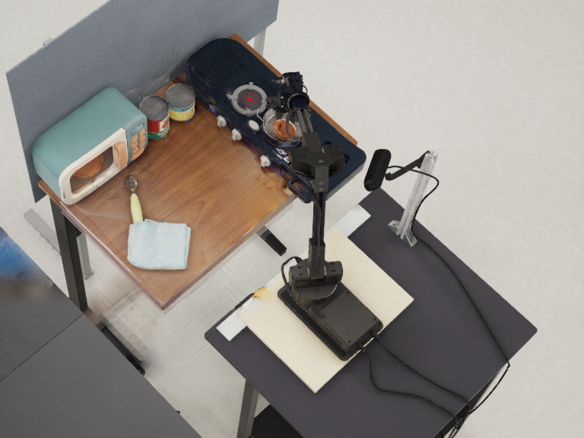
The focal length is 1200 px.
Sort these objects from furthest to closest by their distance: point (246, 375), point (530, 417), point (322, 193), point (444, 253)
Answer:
point (530, 417) > point (444, 253) > point (246, 375) > point (322, 193)

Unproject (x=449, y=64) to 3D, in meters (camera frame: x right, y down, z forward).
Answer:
(0.481, -0.474, 3.664)

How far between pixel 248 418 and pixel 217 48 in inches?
33.55

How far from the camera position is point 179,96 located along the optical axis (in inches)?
105.18

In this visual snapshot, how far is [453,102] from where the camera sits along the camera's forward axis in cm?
360.2

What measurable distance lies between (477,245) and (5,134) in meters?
1.38

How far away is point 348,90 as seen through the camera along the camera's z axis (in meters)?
3.59

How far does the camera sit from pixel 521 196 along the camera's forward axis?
3.47 meters

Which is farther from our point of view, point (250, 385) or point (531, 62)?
point (531, 62)

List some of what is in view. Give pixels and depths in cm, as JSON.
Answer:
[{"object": "utensil", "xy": [134, 183], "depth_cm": 260.0}, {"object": "teal toy microwave", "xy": [80, 142], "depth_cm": 247.7}, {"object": "light blue folded towel", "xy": [147, 237], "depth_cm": 253.4}]

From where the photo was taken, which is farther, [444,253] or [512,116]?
[512,116]

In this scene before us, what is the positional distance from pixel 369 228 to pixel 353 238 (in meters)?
0.04

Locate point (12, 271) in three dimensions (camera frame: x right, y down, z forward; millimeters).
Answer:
(-571, 108, 2444)

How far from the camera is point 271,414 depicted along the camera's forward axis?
2.93 metres

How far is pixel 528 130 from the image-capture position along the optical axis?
3.58 metres

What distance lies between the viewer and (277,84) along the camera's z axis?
271.1cm

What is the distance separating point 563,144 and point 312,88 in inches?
30.18

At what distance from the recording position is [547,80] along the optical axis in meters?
3.67
